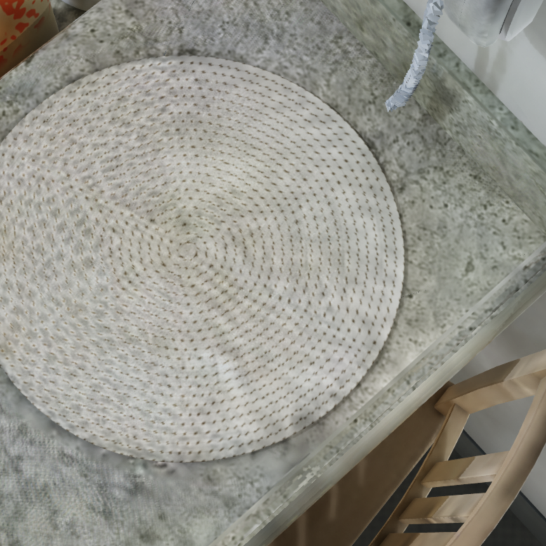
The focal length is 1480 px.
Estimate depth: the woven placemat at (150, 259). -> Approximately 1.39 metres.
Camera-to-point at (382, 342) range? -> Approximately 1.38 metres.
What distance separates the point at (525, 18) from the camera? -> Approximately 1.14 metres.
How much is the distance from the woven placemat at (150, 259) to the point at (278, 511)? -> Approximately 0.26 metres.
